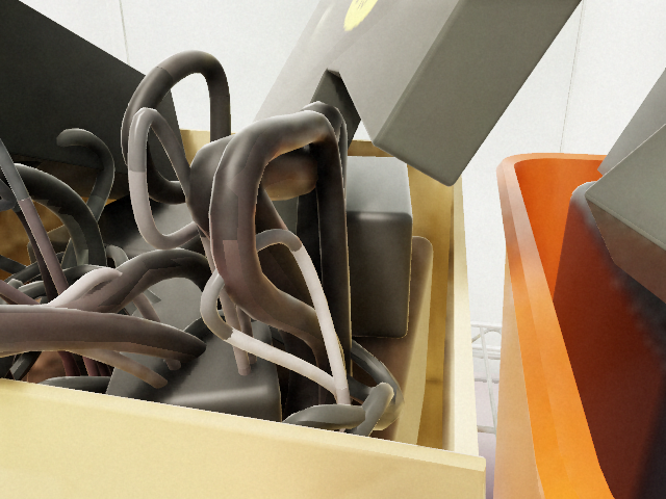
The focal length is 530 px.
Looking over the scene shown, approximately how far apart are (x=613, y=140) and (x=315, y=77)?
0.68 metres

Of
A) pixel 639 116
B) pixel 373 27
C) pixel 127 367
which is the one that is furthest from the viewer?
pixel 639 116

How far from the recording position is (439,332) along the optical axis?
41.3 cm

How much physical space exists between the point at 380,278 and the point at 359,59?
9.7cm

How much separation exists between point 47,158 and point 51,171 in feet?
0.07

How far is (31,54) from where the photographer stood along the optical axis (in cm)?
22.1

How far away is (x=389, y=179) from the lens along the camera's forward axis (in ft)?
0.88

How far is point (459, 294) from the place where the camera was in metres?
0.15

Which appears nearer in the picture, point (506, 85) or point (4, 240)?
point (506, 85)

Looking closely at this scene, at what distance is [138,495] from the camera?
10.3cm

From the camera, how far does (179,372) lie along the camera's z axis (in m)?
0.15

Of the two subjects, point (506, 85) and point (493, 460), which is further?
point (493, 460)

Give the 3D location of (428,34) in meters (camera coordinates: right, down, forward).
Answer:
(0.020, -0.045, 0.111)

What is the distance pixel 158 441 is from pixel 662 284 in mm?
109

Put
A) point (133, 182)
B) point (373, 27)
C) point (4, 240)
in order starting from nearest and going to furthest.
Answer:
point (133, 182) < point (373, 27) < point (4, 240)

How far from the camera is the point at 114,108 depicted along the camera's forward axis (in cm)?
28.4

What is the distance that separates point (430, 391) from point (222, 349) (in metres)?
0.29

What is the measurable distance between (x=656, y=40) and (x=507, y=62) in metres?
0.67

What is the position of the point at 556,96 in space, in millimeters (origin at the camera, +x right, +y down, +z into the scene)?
(420, -289, 988)

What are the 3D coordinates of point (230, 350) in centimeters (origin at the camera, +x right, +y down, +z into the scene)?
(-3.2, 3.2, 16.6)

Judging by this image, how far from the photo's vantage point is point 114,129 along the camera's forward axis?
27.9cm

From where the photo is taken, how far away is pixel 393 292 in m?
0.23

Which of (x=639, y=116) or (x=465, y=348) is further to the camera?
(x=639, y=116)
